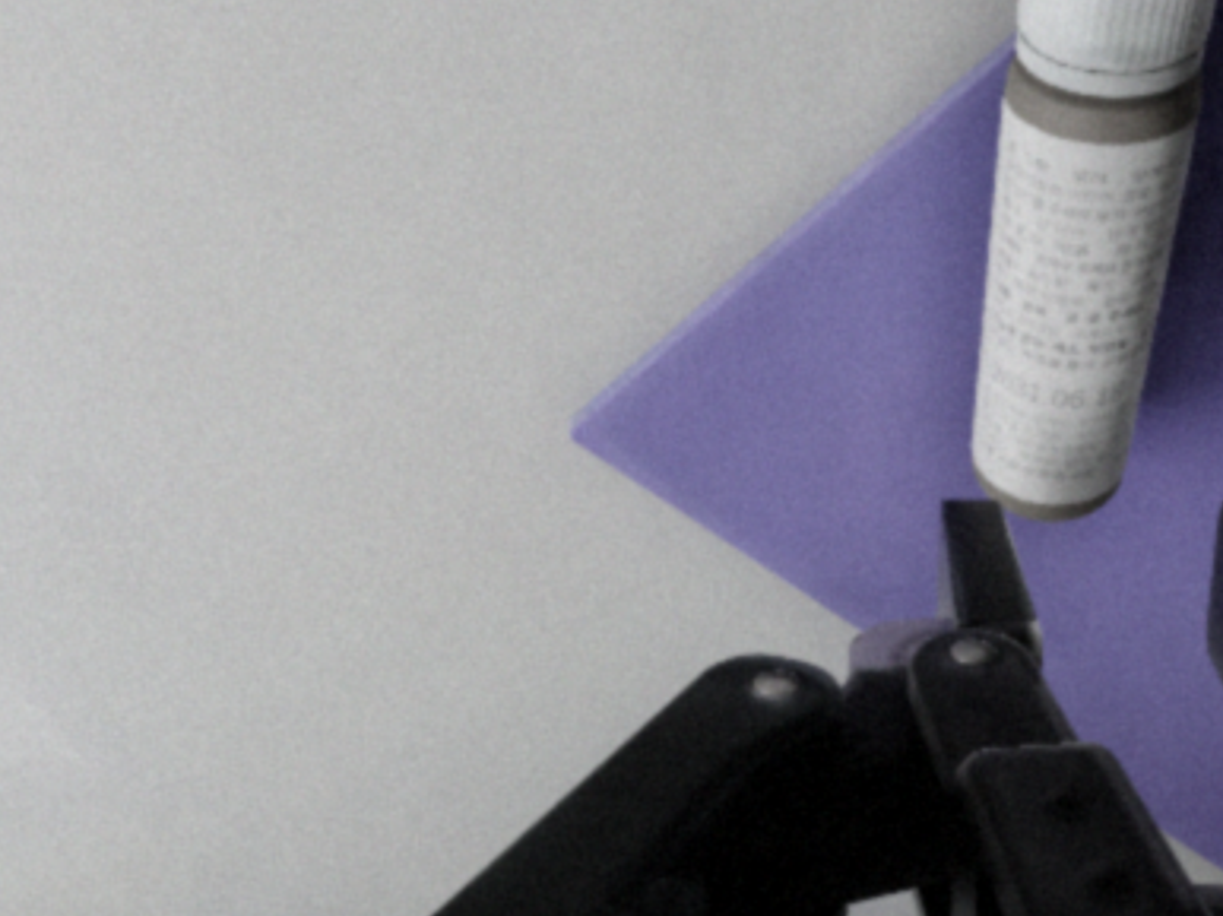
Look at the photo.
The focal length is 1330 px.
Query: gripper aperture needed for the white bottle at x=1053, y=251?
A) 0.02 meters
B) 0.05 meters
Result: A) 0.02 meters
